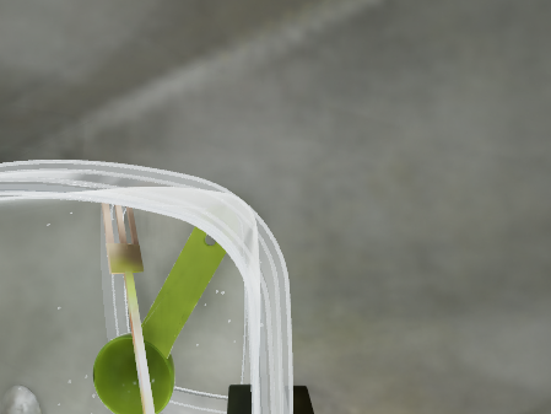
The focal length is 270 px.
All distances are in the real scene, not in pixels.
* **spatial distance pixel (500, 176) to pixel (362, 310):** 8cm.
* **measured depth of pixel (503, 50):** 11cm.
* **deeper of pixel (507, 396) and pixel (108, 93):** Pixel (507, 396).
